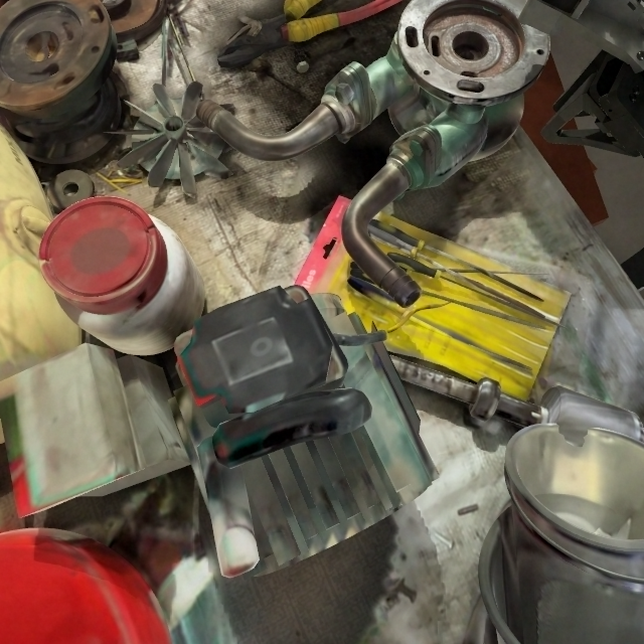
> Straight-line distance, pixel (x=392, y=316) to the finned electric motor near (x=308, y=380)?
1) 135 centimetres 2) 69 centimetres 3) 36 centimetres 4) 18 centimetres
4)
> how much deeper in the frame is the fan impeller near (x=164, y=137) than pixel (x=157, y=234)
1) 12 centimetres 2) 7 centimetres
1)
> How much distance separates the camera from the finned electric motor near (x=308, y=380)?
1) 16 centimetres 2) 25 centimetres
2)
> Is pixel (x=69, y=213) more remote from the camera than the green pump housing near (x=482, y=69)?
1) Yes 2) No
2)
